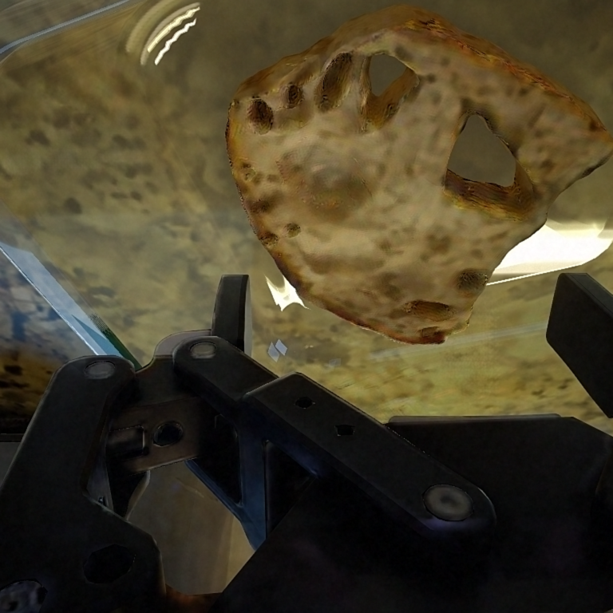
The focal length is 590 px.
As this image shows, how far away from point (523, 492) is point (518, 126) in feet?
0.296

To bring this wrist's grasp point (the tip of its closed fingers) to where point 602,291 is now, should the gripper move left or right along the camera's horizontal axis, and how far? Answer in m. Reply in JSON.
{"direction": "right", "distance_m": 0.047}

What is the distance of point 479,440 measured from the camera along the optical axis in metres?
0.092

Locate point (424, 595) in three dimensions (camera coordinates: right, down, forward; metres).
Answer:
(0.014, 0.033, 0.067)

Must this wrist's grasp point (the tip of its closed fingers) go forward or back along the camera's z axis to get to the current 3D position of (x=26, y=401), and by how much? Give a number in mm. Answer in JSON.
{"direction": "forward", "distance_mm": 90}

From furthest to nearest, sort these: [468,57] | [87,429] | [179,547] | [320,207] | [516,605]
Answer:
1. [179,547]
2. [320,207]
3. [468,57]
4. [87,429]
5. [516,605]

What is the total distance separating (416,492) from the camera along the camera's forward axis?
73 millimetres

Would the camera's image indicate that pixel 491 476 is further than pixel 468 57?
No

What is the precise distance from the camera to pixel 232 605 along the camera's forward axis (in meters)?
0.067

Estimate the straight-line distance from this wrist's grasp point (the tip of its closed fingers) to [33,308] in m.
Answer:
0.134

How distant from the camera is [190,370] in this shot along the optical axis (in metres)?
0.106

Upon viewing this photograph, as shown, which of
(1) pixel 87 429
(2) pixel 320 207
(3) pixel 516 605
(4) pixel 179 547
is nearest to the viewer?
(3) pixel 516 605

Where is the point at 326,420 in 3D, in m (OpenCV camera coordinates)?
(0.003, 0.017, 0.086)

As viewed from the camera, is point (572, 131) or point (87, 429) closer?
point (87, 429)

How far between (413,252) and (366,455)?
95 millimetres

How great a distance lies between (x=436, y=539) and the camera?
0.068 metres

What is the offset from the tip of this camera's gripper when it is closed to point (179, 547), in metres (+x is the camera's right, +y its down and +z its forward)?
(-0.074, 0.096, 0.049)

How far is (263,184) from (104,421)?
78 mm

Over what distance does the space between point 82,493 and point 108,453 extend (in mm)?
32

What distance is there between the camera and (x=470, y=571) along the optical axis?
0.070 metres

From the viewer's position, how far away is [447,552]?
0.222ft

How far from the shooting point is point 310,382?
0.095 metres

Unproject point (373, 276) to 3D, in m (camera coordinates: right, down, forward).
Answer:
(0.020, -0.009, 0.173)

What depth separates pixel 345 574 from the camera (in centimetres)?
7.0

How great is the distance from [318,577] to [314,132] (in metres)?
0.103

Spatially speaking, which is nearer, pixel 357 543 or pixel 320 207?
pixel 357 543
